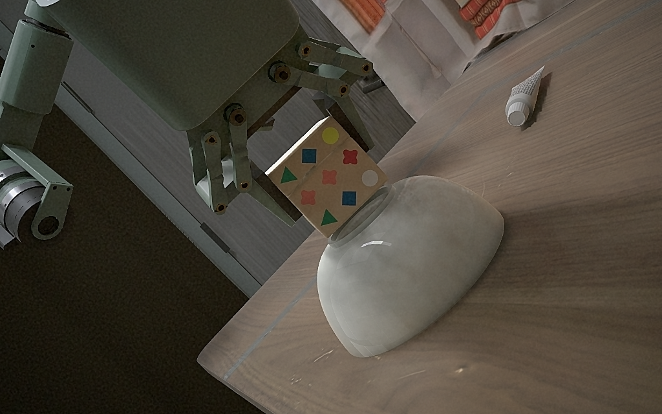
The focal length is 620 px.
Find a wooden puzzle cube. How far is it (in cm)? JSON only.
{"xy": [309, 171], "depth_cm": 39.1}
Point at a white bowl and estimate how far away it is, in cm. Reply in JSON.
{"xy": [434, 229], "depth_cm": 37.0}
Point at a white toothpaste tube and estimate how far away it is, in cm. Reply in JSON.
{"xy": [529, 98], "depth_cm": 53.9}
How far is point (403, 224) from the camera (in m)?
0.375
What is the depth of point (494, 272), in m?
0.358
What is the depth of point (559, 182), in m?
0.389
